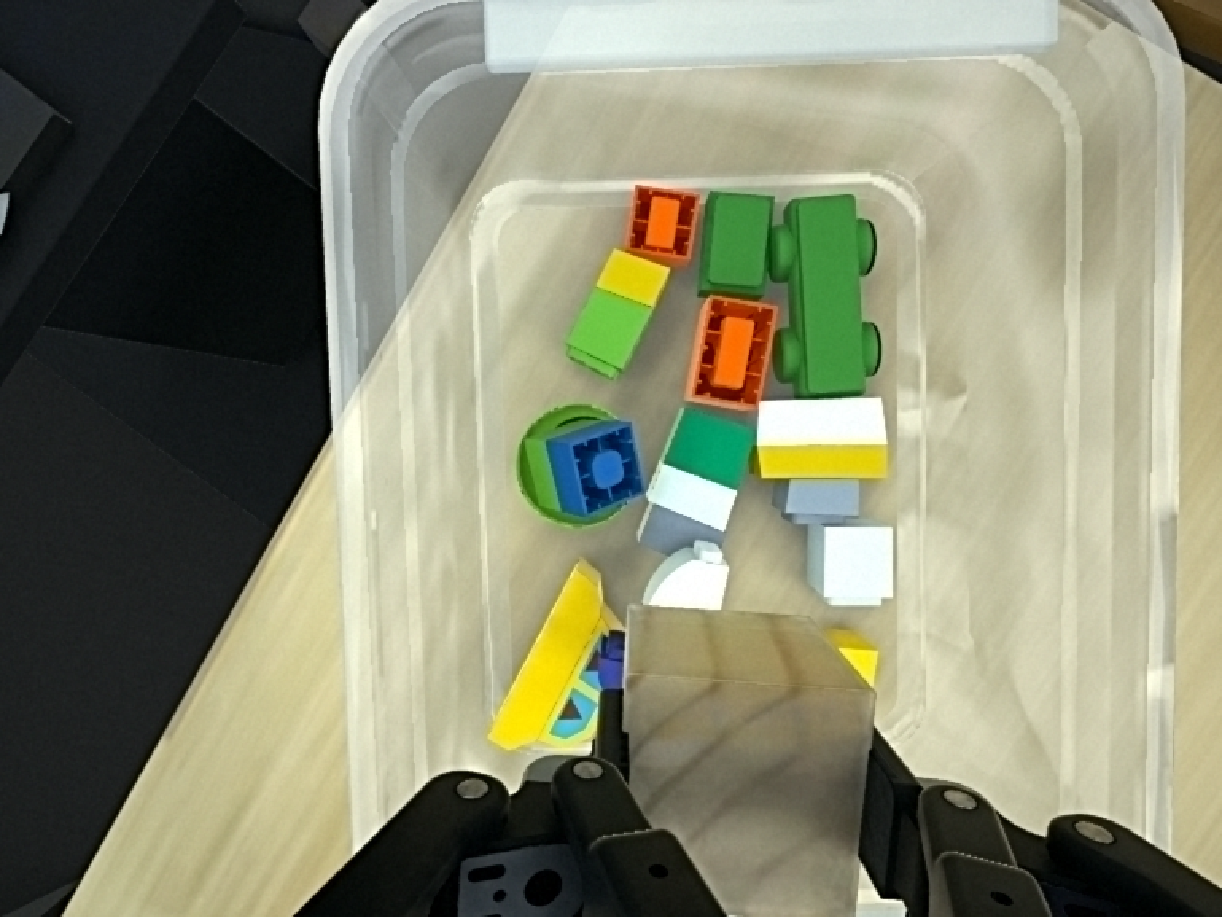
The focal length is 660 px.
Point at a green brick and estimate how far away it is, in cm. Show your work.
Pixel: (726, 276)
Edge pixels: (701, 243), (770, 249)
Span in the image = sqrt((770 - 701)**2 + (249 - 243)**2) = 69 px
Real span ~ 3.3 cm
Distance from the camera = focal length * real span / span in the image = 660 * 3.3 / 69 = 31.6 cm
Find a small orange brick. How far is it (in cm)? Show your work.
Pixel: (665, 212)
Edge pixels: (630, 221), (693, 232)
Span in the image = sqrt((693 - 630)**2 + (232 - 221)**2) = 64 px
Real span ~ 3.2 cm
Distance from the camera = focal length * real span / span in the image = 660 * 3.2 / 64 = 33.0 cm
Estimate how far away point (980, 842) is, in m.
0.100
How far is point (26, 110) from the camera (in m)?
0.329
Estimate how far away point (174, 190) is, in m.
0.655
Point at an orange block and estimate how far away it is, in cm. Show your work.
Pixel: (719, 333)
Edge pixels: (720, 406), (740, 300)
Span in the image = sqrt((740 - 720)**2 + (406 - 300)**2) = 108 px
Real span ~ 5.0 cm
Distance from the camera = focal length * real span / span in the image = 660 * 5.0 / 108 = 30.6 cm
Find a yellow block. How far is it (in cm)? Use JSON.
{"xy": [570, 642], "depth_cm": 32.5}
